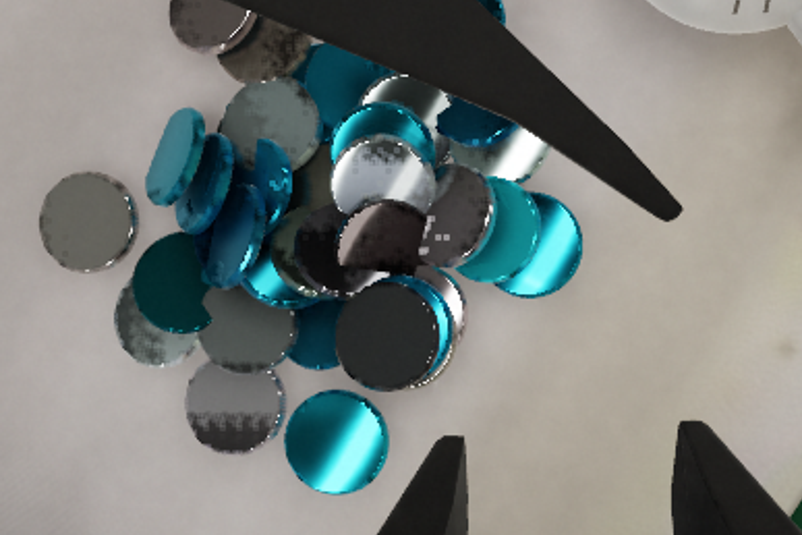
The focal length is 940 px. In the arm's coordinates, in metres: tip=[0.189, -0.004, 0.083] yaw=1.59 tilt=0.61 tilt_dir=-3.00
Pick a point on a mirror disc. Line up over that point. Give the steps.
Mirror disc: at (332, 438)
Where the gripper would land: (592, 362)
Gap right in the picture ≈ -0.068 m
Gap up in the picture ≈ -0.020 m
Picture right, in the arm's axes = (cos(yaw), sin(yaw)) = (cos(1.59), sin(1.59)) = (-0.019, 1.000)
Picture up, in the arm's axes = (-sin(yaw), cos(yaw)) = (-1.000, -0.019)
Move = gap right * picture right + gap up * picture up = -0.068 * (-0.019, 1.000) + (-0.020) * (-1.000, -0.019) = (0.021, -0.068) m
New position = tip + move = (0.189, -0.004) + (0.021, -0.068) = (0.210, -0.072) m
Length of the move = sqrt(0.021^2 + (-0.068)^2) = 0.071 m
Already lined up (within 0.02 m)? 0.071 >= 0.02, so no
